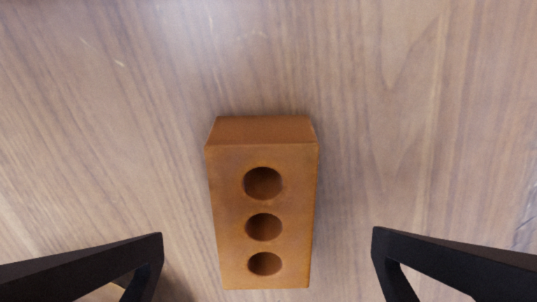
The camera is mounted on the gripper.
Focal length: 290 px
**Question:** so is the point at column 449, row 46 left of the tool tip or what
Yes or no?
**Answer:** No

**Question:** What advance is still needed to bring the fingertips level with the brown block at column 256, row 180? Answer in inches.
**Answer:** 1.7 inches

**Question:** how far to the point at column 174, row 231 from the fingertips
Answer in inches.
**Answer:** 4.3 inches

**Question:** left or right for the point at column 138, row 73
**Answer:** Left

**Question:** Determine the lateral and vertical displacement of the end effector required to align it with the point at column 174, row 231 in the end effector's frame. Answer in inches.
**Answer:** 2.6 inches to the left and 1.4 inches down

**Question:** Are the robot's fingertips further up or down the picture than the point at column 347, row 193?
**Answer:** Down

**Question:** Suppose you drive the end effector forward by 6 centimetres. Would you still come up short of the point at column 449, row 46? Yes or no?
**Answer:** No

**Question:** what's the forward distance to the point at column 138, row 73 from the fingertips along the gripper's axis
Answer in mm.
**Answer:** 49 millimetres

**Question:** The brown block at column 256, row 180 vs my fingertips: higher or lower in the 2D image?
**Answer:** Higher

